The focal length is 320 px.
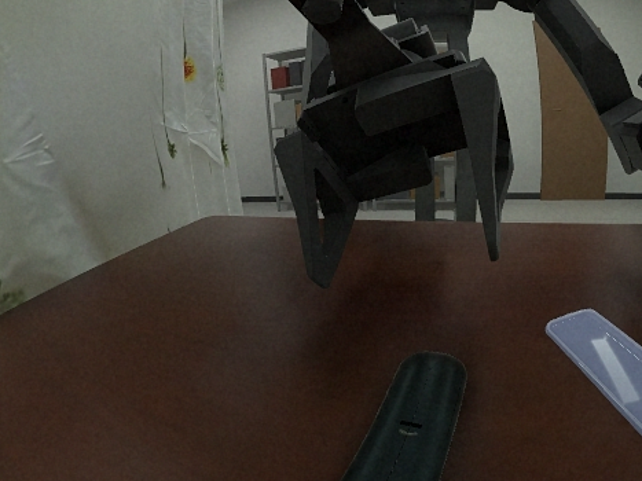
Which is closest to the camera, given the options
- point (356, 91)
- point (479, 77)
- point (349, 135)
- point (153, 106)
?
point (479, 77)

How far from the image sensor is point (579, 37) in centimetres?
32.9

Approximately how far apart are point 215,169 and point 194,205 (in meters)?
0.108

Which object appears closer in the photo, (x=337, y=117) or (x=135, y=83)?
(x=337, y=117)

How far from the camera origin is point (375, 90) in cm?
14.9

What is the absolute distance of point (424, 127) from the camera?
176 mm

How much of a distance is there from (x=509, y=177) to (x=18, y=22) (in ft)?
1.827

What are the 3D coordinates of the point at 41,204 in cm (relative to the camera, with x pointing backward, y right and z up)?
(-32.8, -38.5, 3.7)

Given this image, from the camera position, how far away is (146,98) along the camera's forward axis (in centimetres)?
48.8

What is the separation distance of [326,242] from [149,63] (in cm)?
54.7

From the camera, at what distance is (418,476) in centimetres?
10.8

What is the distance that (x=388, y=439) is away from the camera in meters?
0.129

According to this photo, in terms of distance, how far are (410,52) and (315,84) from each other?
1.142 ft

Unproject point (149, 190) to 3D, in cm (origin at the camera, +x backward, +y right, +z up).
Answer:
(-53.4, -31.7, 8.6)

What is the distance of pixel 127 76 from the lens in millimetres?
434

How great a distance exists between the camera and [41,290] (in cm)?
33.6

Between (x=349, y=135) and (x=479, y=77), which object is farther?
(x=349, y=135)
